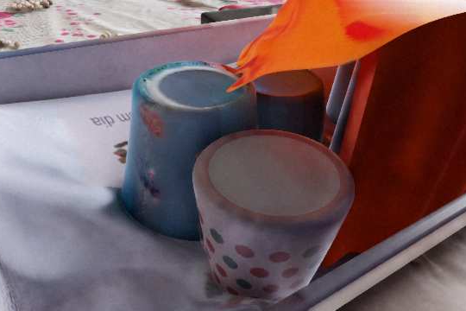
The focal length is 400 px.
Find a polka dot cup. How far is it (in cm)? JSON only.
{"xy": [286, 227], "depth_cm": 14.1}
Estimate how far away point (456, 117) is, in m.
0.163
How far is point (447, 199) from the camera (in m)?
0.211
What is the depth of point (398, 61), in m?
0.144
